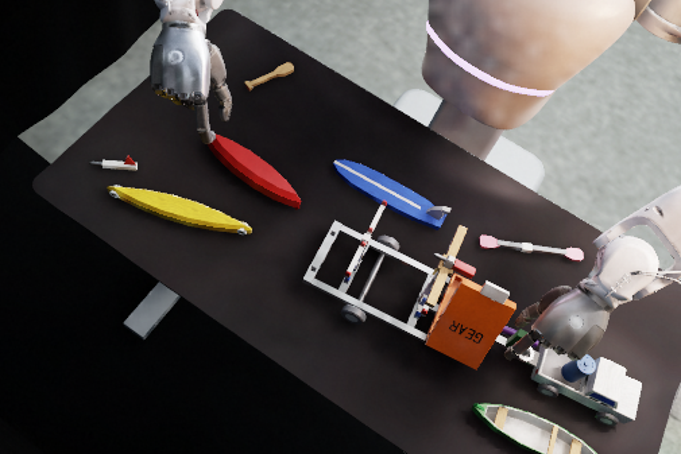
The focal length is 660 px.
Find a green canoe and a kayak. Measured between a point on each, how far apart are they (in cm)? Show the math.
Green canoe: at (537, 438), depth ≈ 111.7 cm
Kayak: at (177, 209), depth ≈ 119.4 cm
Gap in the image plane ≈ 73.3 cm
Depth gap = 119.4 − 111.7 = 7.7 cm
Total distance = √(gap in the image plane² + depth gap²) = √(73.3² + 7.7²) = 73.7 cm
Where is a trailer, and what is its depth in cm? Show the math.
Pixel: (474, 330)
Edges: (327, 232), (487, 351)
Size in pixels = √((487 − 327)² + (351 − 232)²) = 199 px
True size ≈ 35.2 cm
Distance = focal length × true size / size in pixels = 660 × 35.2 / 199 = 116.7 cm
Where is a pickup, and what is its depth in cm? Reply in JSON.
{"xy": [596, 391], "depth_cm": 109.0}
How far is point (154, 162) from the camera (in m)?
1.27
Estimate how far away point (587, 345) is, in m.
1.00
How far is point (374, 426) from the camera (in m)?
1.09
